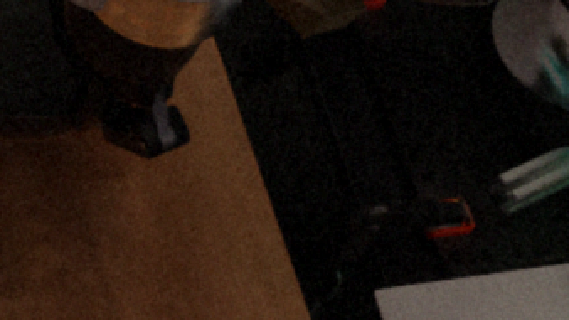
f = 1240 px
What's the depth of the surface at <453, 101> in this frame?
103 centimeters.

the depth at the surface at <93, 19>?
60 centimeters.

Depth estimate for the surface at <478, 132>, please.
102 centimeters.

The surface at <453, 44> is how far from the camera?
107 centimeters.

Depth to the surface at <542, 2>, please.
96 centimeters.

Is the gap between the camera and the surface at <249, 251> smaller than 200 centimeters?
Yes.

